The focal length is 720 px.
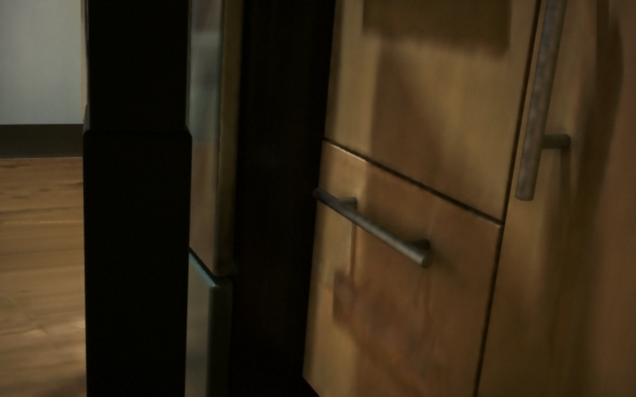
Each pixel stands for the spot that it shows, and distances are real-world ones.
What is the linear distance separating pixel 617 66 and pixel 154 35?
0.280m

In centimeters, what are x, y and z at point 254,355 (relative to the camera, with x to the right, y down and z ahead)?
(-7.5, 18.5, 84.8)

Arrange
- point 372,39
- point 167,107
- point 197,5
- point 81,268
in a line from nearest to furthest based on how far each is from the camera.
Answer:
point 167,107 < point 372,39 < point 197,5 < point 81,268

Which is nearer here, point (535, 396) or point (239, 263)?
point (535, 396)

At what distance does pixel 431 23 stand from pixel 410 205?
0.159 m

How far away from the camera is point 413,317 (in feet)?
2.134

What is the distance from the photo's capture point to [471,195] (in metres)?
0.568

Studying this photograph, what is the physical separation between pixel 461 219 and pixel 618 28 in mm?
200

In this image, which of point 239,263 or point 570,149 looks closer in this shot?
point 570,149

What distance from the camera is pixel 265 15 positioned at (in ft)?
2.412

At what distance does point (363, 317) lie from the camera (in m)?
0.733

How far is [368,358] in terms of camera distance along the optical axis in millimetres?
727

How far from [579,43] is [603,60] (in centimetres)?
2.3

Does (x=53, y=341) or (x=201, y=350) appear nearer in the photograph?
(x=201, y=350)

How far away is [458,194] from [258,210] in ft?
0.917

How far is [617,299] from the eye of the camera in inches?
17.61

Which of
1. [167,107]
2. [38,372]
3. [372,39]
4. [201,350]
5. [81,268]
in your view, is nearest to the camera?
[167,107]

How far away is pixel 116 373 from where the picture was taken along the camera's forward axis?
36.5 centimetres

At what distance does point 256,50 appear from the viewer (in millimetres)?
741

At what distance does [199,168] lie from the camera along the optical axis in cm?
82.2

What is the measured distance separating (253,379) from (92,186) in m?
0.569

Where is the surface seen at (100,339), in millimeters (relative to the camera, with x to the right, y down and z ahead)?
(-108, 70, 357)

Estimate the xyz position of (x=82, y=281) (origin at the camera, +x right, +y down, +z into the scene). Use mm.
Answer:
(-456, 162, 1392)
